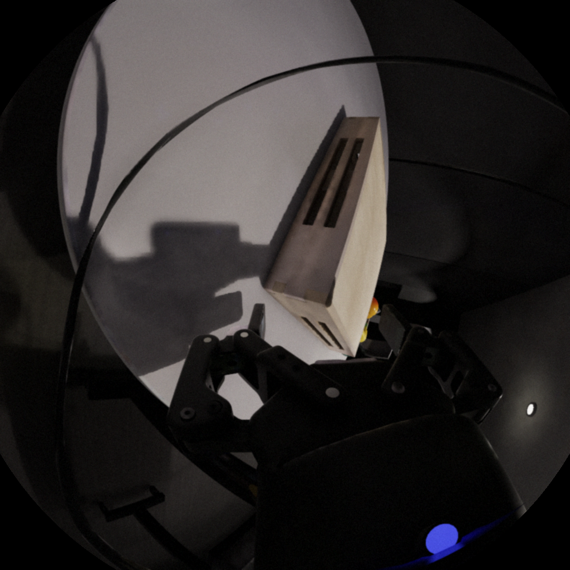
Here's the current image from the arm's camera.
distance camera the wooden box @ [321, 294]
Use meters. Approx. 0.162m
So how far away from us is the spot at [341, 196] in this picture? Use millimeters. Approx. 310mm
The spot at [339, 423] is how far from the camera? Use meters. Approx. 0.066m
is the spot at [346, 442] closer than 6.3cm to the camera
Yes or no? Yes
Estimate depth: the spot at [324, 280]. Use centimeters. Approx. 16.6cm
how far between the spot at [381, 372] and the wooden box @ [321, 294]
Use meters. Approx. 0.081m
